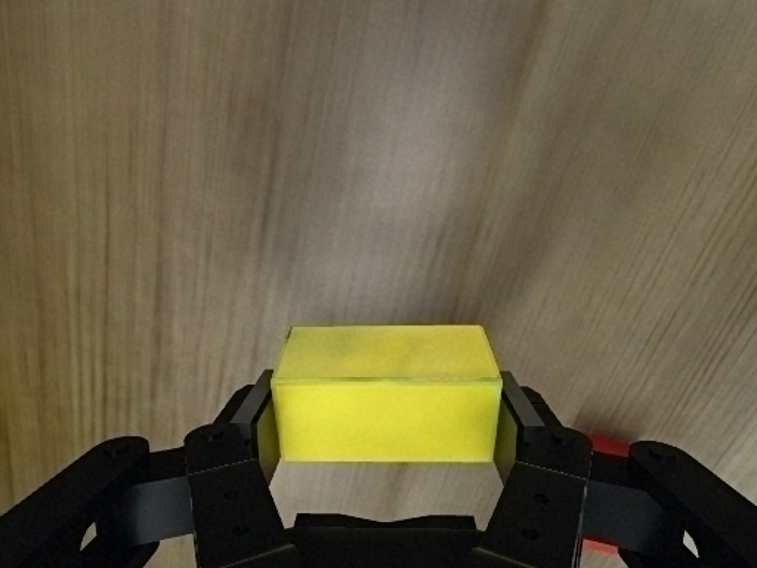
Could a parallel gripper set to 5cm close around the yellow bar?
yes
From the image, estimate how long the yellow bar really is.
6.0cm
